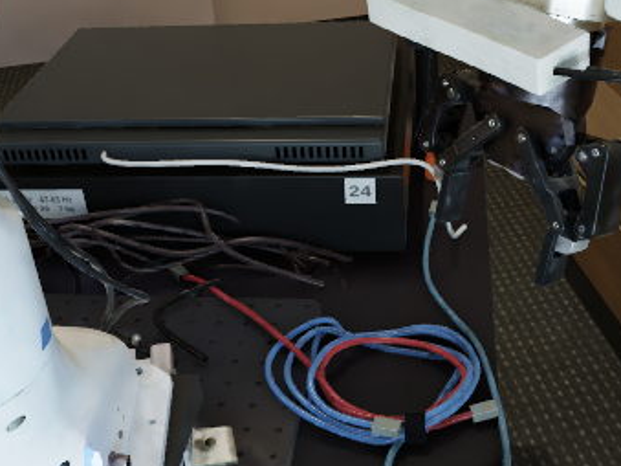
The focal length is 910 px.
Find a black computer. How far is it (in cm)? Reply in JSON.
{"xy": [211, 105], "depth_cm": 91.9}
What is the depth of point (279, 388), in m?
0.752
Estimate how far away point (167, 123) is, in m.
0.900
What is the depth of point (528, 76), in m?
0.451
